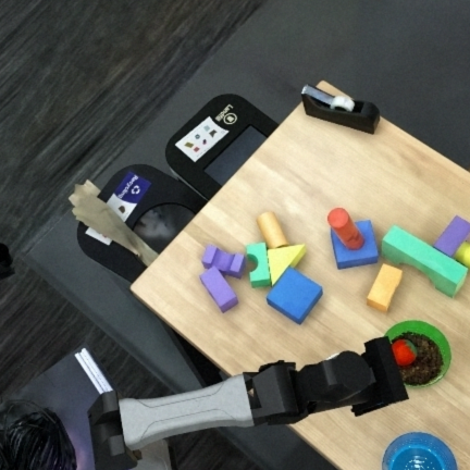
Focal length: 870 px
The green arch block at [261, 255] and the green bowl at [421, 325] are 0.32 m apart.
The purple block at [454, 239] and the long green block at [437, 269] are 0.06 m apart.
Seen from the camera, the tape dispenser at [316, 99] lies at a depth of 1.76 m.
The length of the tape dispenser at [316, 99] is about 0.16 m.
